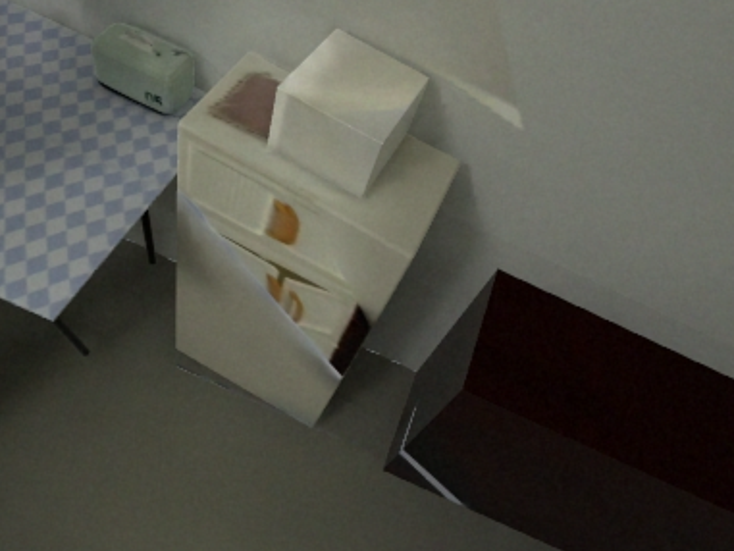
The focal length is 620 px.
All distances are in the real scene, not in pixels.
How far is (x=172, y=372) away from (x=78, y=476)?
347mm

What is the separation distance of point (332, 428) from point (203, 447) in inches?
14.12

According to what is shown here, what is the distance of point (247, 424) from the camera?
68.18 inches

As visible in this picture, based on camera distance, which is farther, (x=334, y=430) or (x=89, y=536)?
(x=334, y=430)

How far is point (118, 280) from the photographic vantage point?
1866 millimetres

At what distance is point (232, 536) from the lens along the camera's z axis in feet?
5.16

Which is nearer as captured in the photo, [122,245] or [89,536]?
[89,536]

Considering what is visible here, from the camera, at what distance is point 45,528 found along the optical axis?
1483 millimetres

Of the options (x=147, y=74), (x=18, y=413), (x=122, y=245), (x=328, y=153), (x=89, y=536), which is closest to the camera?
(x=328, y=153)

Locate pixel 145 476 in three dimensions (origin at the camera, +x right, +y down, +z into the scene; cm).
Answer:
(-56.6, 51.3, 159.7)

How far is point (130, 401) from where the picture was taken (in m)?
1.69

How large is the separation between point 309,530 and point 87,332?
823 mm

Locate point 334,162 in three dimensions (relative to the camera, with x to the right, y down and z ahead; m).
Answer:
(-0.056, -0.192, 1.056)

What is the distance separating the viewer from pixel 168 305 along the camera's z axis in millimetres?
1863

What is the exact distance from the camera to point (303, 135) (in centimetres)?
104.0

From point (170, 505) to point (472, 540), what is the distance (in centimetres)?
81.9

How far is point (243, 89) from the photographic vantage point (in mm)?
1155
